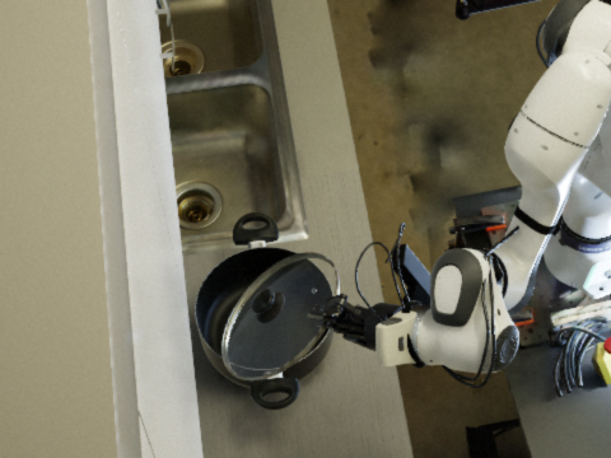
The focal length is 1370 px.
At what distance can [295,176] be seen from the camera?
2657 mm

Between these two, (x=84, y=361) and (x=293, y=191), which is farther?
(x=293, y=191)

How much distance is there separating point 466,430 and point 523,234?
3.509ft

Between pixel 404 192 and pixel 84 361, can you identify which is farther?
pixel 404 192

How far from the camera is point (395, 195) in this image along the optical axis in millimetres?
3755

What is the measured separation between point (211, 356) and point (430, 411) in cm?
116.1

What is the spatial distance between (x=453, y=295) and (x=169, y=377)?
654 millimetres

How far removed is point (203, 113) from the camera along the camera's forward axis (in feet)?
9.333

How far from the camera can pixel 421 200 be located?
3743 millimetres

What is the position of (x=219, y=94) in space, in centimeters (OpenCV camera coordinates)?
(-17.6, -27.5, 280.4)

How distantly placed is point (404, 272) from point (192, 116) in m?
0.926

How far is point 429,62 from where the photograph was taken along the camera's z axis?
399.2 centimetres

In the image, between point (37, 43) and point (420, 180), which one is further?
point (420, 180)

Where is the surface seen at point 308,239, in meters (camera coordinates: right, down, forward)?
(0.006, 0.020, 2.584)

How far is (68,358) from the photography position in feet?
3.517

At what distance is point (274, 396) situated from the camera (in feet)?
7.928

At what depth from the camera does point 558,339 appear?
8.083ft

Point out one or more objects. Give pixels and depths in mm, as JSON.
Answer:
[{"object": "clear glass pot lid", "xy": [245, 337], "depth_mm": 2254}]
